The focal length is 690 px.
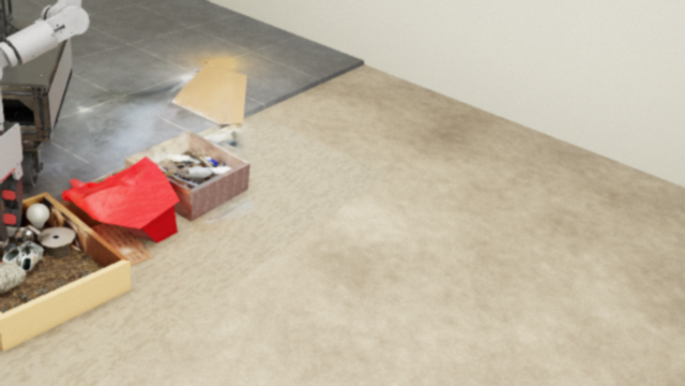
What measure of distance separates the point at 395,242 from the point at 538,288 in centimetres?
48.3

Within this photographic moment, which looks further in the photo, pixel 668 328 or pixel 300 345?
pixel 668 328

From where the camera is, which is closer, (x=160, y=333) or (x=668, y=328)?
(x=160, y=333)

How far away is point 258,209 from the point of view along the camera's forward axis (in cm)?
233.4

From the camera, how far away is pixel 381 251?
223.6 centimetres

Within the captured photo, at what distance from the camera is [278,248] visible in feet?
7.116

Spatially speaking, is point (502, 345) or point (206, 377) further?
point (502, 345)

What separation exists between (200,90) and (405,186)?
103.1cm

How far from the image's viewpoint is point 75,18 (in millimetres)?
1811

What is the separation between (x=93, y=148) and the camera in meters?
2.470

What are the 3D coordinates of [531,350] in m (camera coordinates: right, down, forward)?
(0.536, 0.445, 1.944)

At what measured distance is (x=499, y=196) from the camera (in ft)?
8.703

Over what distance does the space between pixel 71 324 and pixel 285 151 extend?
45.71 inches

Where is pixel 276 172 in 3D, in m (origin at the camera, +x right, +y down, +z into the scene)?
(-0.246, -0.078, 2.560)

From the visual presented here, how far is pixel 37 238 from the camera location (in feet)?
6.361

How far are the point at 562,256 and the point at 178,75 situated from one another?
1.838 m

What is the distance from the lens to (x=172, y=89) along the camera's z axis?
2977 mm
